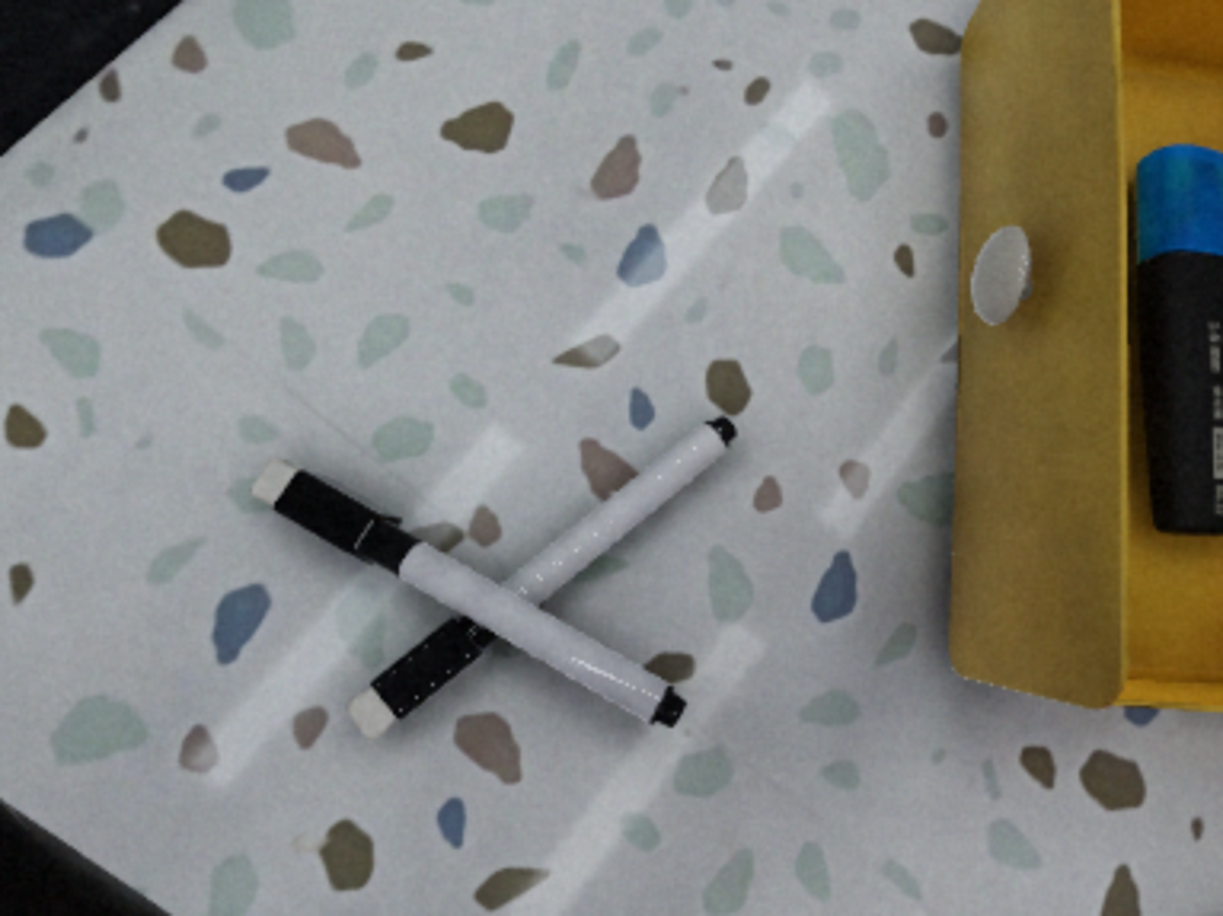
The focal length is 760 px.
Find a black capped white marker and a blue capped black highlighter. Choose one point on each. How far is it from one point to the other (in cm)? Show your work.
Black capped white marker: at (461, 588), depth ≈ 16.9 cm
Blue capped black highlighter: at (1202, 298), depth ≈ 19.8 cm
Gap in the image plane ≈ 19.7 cm
Depth gap = 19.8 - 16.9 = 2.9 cm
Total distance = √(gap in the image plane² + depth gap²) = √(19.7² + 2.9²) = 19.9 cm
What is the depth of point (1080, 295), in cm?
15.1
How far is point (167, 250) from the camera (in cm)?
19.3
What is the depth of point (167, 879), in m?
0.171
